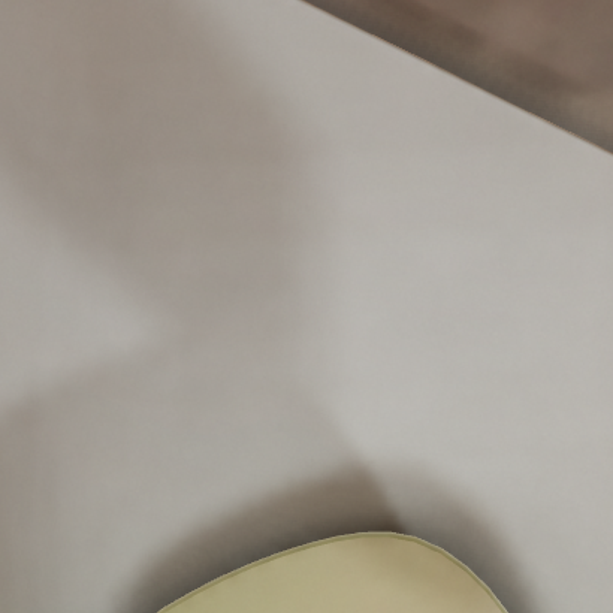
Query: What's the distance to the spot at pixel column 452, row 518 from the camera position?
Result: 24.1 centimetres
Query: Find the distance between the spot at pixel column 304, row 328 and the camera.
Result: 24.1 centimetres
Query: What is the distance between the camera and the spot at pixel column 120, row 178?
Result: 24.3 centimetres
Query: From where this photo was taken, how far away is the spot at pixel column 377, row 431?
Result: 24.1 centimetres
Query: Tell me if the spot at pixel column 192, row 272 is nearer to the camera than 50 centimetres.
Result: yes
Query: What's the range from the camera to the spot at pixel column 549, row 552?
Result: 24.0 centimetres
Query: From this vantage point, how far off is the spot at pixel column 135, row 15?
Result: 24.3 centimetres
